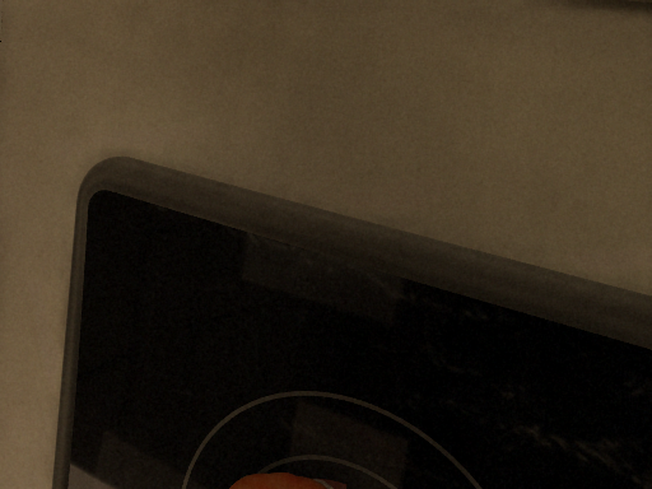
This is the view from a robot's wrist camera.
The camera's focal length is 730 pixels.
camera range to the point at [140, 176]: 17.7 cm
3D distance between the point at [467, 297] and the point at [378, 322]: 2.0 cm
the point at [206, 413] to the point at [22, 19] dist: 11.5 cm
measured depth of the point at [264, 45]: 16.1 cm
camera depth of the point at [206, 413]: 17.7 cm
